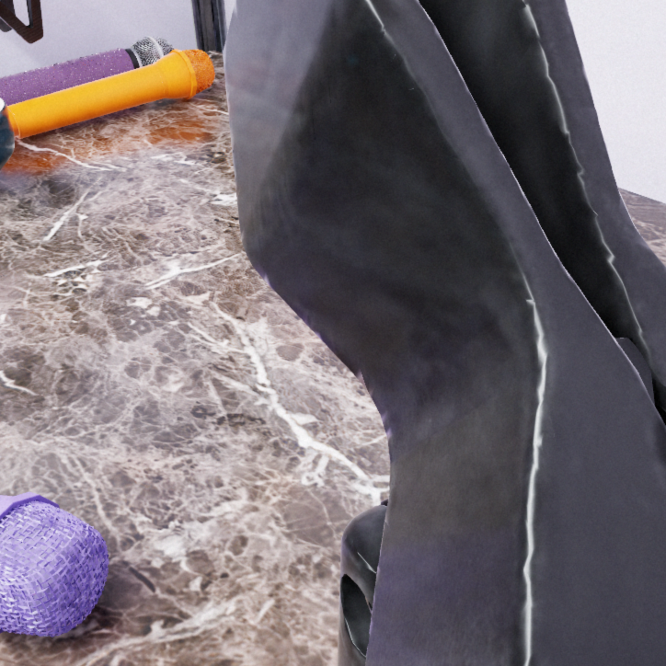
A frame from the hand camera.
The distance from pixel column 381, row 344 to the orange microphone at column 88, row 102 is 76.7 cm.
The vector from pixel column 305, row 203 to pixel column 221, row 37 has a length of 105.1 cm.
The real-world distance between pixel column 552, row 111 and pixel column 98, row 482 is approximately 34.3 cm.
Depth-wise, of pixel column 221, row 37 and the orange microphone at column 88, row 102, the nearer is the orange microphone at column 88, row 102.
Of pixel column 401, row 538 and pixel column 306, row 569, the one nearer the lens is pixel column 401, row 538.
